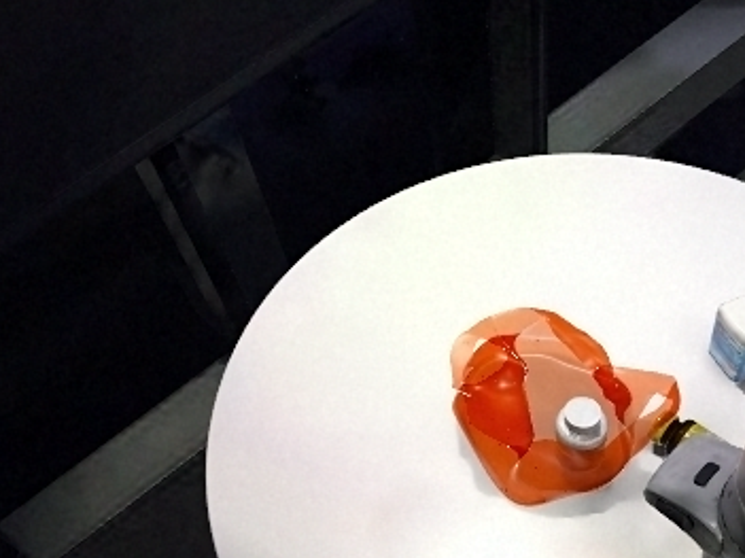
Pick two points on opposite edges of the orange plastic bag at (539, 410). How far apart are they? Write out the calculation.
Physical size: about 22.2 cm
Opposite edges: (450, 362), (632, 460)
Size in the image = sqrt((632 - 450)^2 + (460 - 362)^2) = 207 px
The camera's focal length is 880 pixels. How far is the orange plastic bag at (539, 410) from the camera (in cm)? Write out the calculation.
Depth = focal length * physical size / size in the image = 880 * 22.2 / 207 = 94.4 cm
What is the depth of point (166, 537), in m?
2.267
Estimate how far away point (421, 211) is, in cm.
130.0
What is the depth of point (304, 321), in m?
1.223
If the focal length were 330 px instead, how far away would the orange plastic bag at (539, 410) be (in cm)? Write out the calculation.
Depth = focal length * physical size / size in the image = 330 * 22.2 / 207 = 35.4 cm
